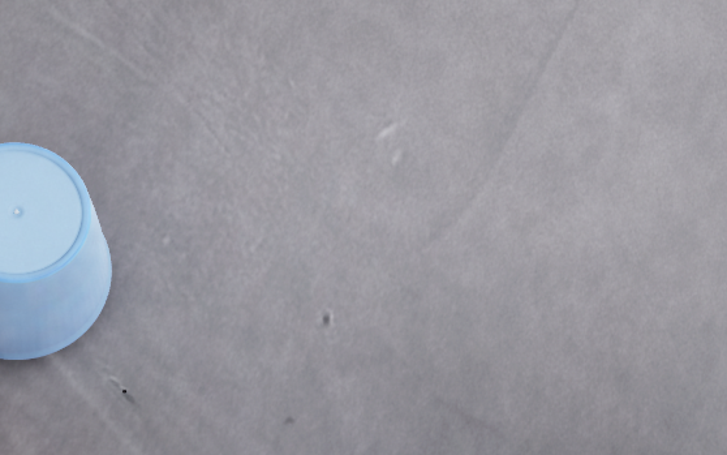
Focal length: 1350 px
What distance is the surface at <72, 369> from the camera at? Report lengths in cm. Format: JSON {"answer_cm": 62.6}
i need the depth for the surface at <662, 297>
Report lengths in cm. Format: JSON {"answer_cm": 70.5}
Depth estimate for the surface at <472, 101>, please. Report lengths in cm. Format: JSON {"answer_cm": 70.7}
